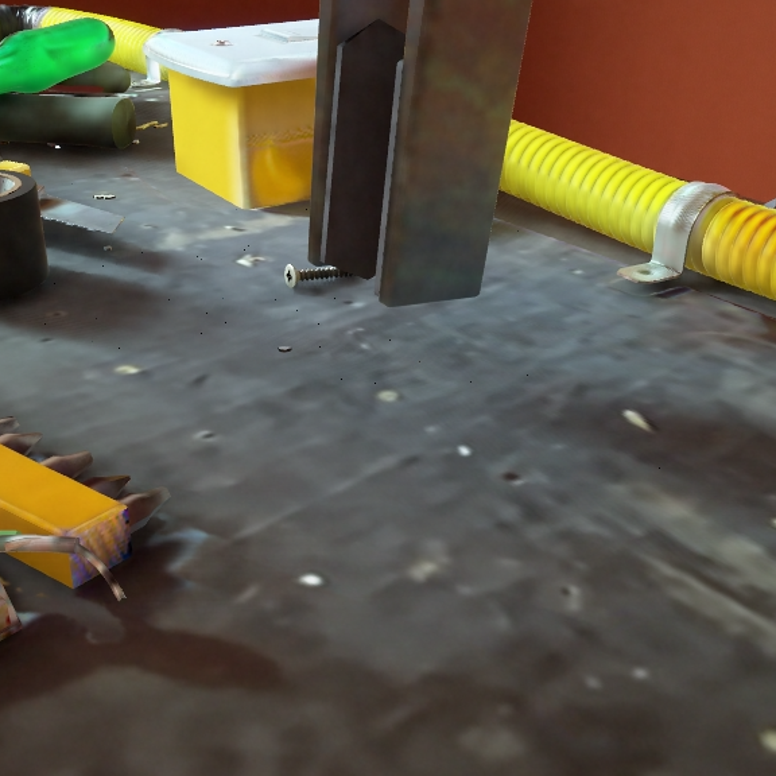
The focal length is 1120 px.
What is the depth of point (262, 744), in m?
0.17
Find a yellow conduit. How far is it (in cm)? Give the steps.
Location: (578, 194)
Edge pixels: (574, 220), (599, 151)
Span in pixels = √((599 − 574)² + (220 − 151)²) = 73 px
Physical span ≈ 2.3 cm
Distance = focal length × physical span / span in pixels = 1120 × 2.3 / 73 = 35.3 cm
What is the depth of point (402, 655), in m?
0.18
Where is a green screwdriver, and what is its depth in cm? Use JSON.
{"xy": [12, 72], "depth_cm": 45.7}
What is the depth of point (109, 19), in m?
0.62
